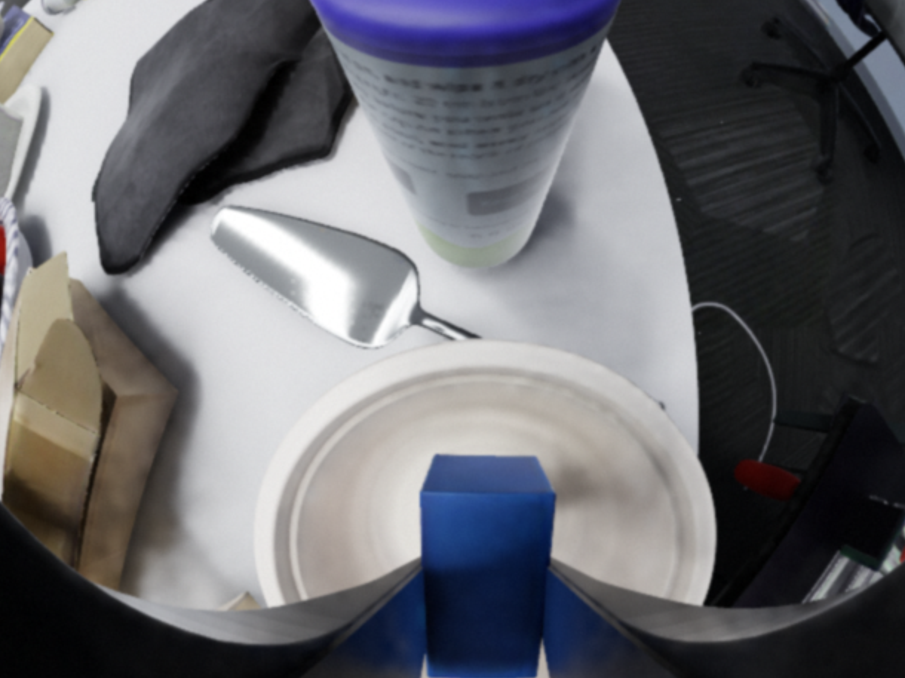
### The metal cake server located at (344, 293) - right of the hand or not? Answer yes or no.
no

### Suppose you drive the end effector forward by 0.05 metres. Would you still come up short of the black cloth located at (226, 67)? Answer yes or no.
yes

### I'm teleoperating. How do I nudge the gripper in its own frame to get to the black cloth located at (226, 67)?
left: 0.129 metres, then up: 0.165 metres, then forward: 0.118 metres

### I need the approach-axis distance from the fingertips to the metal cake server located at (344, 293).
0.096 metres

